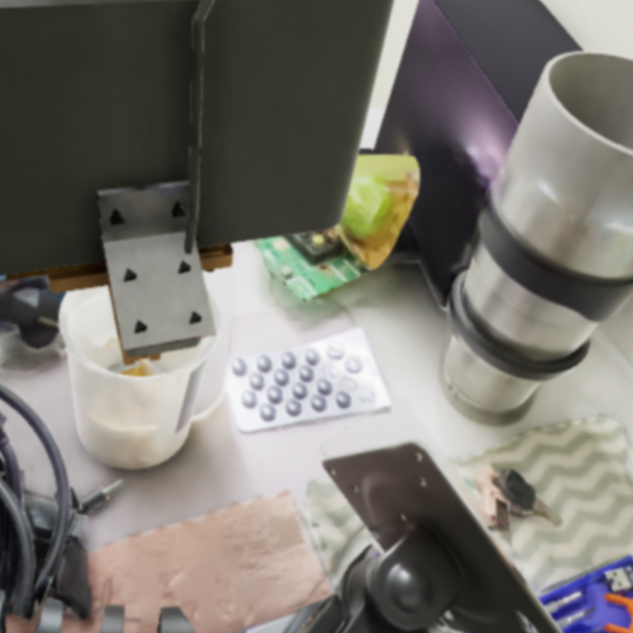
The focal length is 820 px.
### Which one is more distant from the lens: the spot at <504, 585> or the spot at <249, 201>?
spot at <504, 585>

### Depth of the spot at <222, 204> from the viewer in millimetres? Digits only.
252

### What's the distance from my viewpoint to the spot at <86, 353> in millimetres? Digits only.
465

